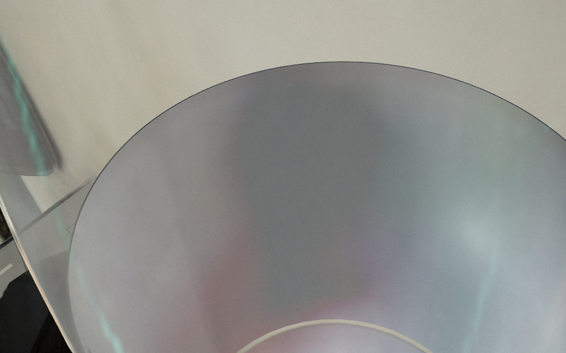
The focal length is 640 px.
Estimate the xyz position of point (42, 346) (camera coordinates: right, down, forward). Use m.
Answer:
(-0.025, 0.018, 0.067)

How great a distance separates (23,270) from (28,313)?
1.761 feet

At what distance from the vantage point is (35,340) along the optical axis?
6.7 cm

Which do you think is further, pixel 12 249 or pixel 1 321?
pixel 12 249

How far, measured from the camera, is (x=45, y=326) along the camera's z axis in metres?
0.07

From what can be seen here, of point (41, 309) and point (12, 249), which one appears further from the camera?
point (12, 249)

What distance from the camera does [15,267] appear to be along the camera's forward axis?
563 millimetres

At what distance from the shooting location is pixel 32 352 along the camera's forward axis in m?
0.07

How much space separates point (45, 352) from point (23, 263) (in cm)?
54.3

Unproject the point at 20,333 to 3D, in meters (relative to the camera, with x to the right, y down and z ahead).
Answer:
(-0.028, 0.017, 0.068)

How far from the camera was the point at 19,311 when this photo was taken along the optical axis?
0.235ft

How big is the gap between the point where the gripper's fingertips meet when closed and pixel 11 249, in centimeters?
52.5

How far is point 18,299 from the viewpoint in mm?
74

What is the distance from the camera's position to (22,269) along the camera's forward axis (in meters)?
0.56

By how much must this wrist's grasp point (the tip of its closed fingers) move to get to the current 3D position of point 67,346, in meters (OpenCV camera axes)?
(-0.033, 0.015, -0.033)

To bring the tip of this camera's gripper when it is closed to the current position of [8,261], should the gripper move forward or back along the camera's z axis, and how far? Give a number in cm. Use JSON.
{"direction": "forward", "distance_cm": 45.5}

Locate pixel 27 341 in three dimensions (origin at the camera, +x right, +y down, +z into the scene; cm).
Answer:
(-2.7, 1.7, 6.7)

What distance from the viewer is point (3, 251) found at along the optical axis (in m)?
0.56

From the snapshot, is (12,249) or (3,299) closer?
(3,299)

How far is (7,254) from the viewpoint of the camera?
562 mm
